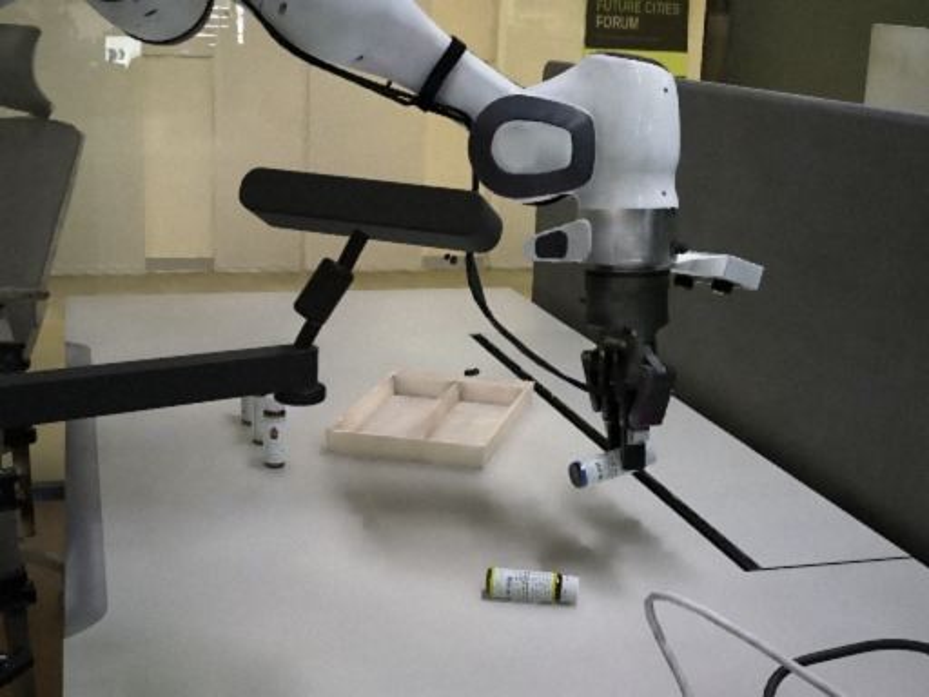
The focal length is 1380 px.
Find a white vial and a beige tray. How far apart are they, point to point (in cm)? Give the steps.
White vial: pixel (599, 461), depth ≈ 121.3 cm
Beige tray: pixel (425, 420), depth ≈ 159.6 cm
Difference in the image plane ≈ 16.5 cm
Depth difference = 159.6 - 121.3 = 38.3 cm
Total distance = √(difference in the image plane² + depth difference²) = √(16.5² + 38.3²) = 41.7 cm
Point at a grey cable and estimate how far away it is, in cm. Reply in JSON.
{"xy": [708, 616], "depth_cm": 82.9}
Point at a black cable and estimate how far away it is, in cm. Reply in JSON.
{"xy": [837, 652], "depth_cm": 83.0}
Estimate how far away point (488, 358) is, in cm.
198.1
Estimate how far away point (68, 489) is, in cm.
143.1
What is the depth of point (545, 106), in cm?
116.4
